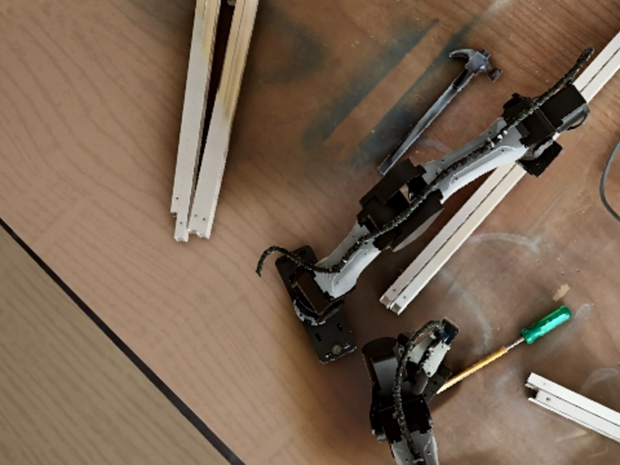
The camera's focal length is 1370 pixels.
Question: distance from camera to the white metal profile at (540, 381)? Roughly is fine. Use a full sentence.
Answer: The white metal profile at (540, 381) lies at roughly 2.3m from the camera.

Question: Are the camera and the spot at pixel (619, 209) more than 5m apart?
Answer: No

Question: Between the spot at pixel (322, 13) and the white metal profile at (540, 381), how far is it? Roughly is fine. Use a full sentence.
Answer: The vector from the white metal profile at (540, 381) to the spot at pixel (322, 13) has a length of 0.8m.

